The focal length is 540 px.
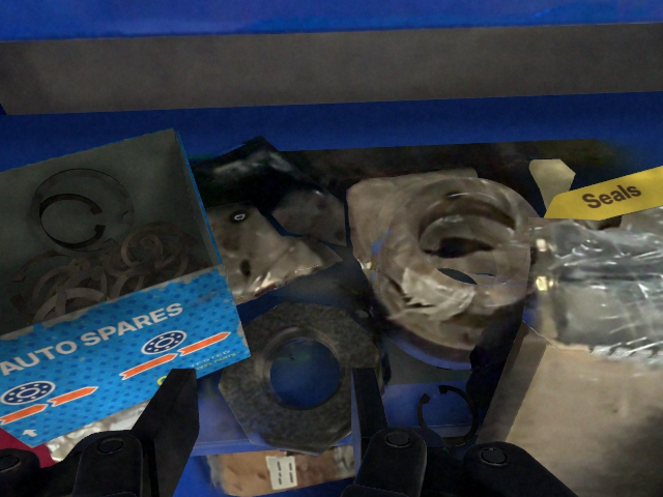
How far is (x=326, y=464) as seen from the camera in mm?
646

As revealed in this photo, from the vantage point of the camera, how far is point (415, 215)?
40.8 cm

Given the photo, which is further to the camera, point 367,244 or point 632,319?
point 367,244

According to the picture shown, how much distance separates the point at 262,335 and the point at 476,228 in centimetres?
19.4

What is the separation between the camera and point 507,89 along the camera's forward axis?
705 mm

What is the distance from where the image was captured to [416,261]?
0.38 m

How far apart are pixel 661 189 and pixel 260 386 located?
343mm

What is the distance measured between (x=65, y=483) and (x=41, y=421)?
0.828 feet

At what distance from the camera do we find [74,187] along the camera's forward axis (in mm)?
370

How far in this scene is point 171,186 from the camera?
405 mm

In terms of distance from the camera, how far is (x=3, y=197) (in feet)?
1.16

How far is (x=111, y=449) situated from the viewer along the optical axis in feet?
0.36

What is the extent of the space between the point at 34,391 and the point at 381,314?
0.25 m

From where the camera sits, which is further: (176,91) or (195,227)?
(176,91)

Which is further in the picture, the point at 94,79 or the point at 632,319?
the point at 94,79

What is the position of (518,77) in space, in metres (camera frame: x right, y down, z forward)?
(0.241, -0.221, 0.690)

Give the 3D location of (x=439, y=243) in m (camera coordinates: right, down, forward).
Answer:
(0.089, -0.004, 0.440)
